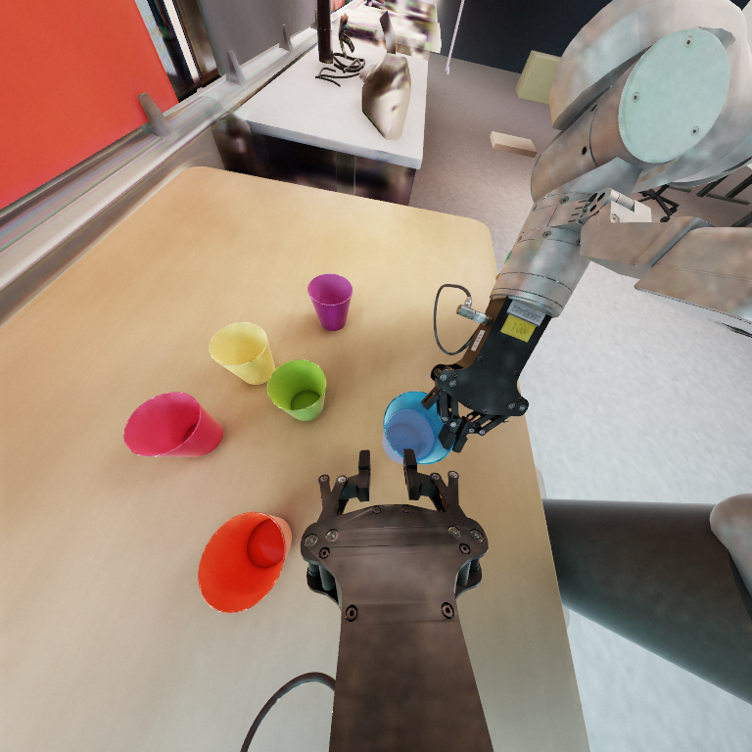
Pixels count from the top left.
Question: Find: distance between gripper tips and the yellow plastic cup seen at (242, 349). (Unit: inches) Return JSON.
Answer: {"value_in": 12.3}

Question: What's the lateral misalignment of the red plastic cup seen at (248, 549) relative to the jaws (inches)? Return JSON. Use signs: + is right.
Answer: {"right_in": -6.4}

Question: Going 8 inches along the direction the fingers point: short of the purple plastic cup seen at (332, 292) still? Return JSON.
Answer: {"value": true}

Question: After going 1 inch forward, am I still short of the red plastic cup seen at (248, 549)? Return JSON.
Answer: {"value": true}

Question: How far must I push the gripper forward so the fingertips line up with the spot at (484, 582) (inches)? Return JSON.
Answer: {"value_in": 1.3}

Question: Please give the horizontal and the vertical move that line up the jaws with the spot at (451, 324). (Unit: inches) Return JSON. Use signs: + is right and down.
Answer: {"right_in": 6.2, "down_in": -2.2}

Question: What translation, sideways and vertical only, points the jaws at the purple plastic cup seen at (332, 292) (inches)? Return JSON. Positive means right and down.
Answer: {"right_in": -3.5, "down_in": -4.8}

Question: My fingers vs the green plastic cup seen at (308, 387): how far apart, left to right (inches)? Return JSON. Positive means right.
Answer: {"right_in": -4.6}

